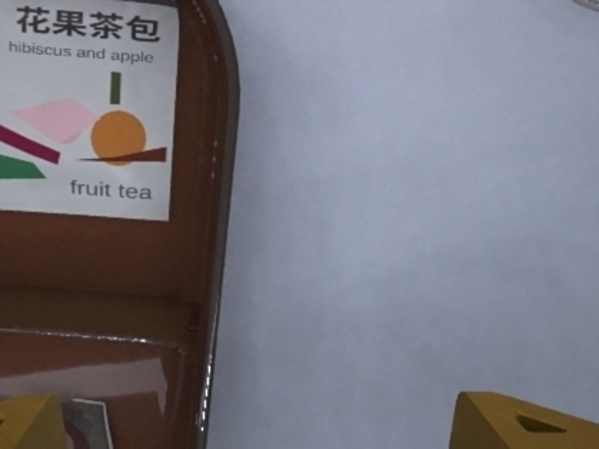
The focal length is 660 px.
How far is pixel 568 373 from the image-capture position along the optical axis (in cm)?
27.6

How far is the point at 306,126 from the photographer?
236 millimetres

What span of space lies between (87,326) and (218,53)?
9.9 centimetres

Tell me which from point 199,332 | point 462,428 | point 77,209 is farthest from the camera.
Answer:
point 77,209

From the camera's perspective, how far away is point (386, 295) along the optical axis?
0.844 ft

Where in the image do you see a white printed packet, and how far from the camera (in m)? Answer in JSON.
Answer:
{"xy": [103, 116], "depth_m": 0.216}

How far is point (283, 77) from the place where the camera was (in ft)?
0.756

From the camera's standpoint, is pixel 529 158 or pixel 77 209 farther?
pixel 529 158

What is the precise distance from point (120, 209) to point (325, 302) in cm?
8.5

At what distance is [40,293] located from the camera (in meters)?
0.229

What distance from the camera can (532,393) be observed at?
27.6 cm

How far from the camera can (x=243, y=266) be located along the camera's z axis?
24.7cm

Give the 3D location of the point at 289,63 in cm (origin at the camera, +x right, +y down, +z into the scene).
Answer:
(-0.4, -5.6, 22.9)

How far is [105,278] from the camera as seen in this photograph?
0.238 metres

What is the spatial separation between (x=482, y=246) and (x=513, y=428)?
0.181 m

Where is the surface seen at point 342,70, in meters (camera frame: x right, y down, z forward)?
(0.015, -0.054, 0.232)

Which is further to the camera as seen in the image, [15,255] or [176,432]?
[176,432]

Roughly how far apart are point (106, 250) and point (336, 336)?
94 millimetres
